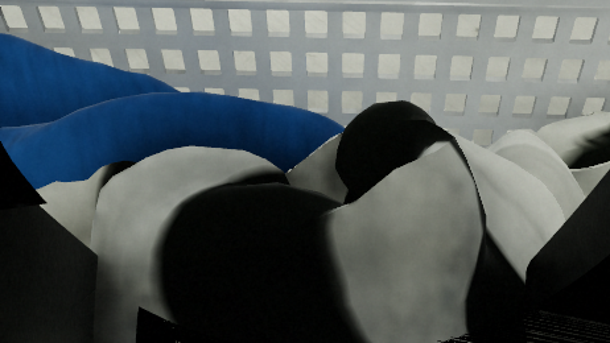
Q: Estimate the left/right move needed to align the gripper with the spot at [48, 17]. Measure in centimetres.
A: Left 13.2 cm.
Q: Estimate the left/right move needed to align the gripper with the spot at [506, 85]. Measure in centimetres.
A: Right 5.3 cm.
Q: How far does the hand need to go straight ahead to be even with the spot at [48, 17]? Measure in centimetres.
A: Around 22.3 cm.
